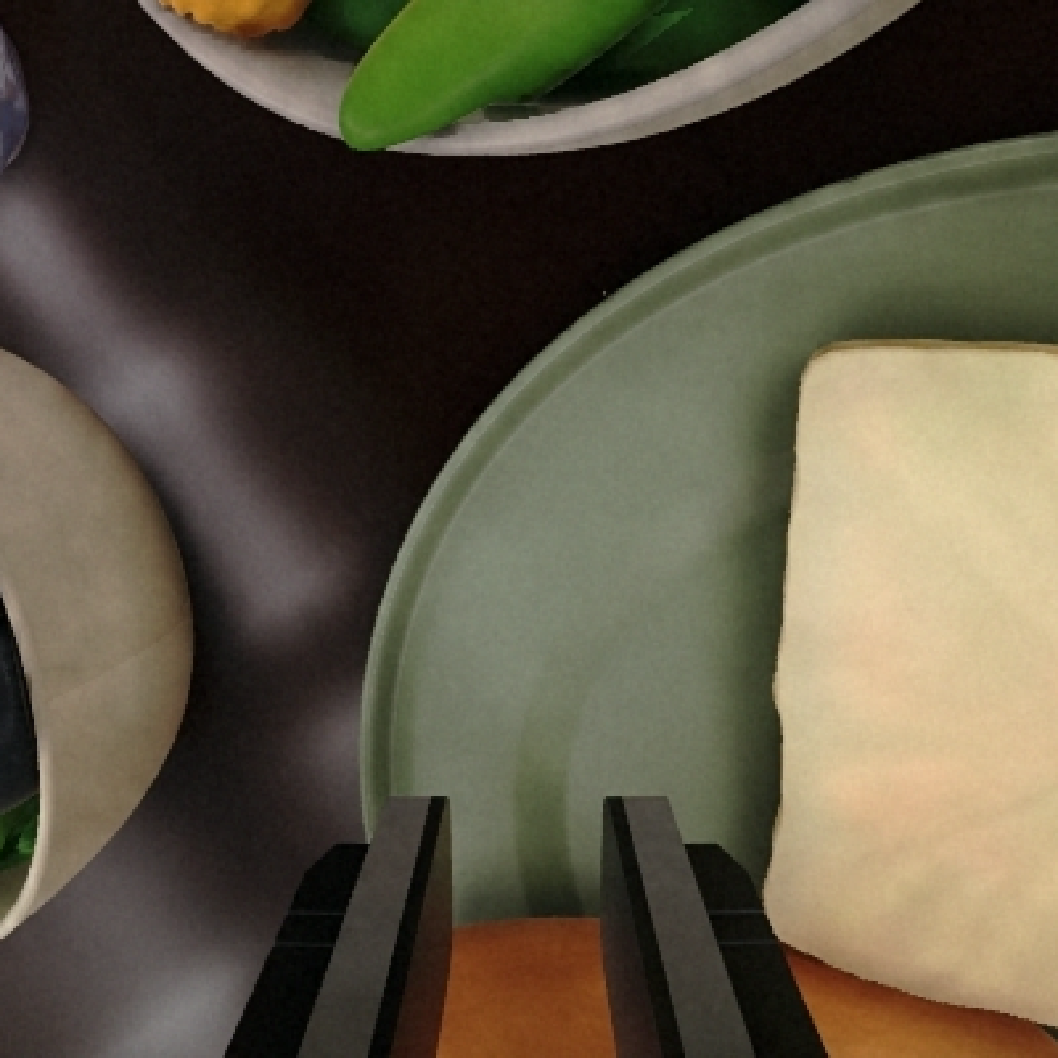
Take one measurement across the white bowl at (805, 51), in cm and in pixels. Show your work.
Actual size: about 5.2 cm
Edge pixels: (461, 155), (909, 10)
Apparent size = sqrt((909 - 461)^2 + (155 - 10)^2) = 471 px
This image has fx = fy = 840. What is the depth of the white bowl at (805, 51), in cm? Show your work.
Distance = focal length * actual size / apparent size = 840 * 5.2 / 471 = 9.3 cm
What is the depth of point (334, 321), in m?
0.195
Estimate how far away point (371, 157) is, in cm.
18.1
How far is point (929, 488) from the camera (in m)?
0.125
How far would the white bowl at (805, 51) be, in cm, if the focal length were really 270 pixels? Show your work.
Distance = focal length * actual size / apparent size = 270 * 5.2 / 471 = 3.0 cm
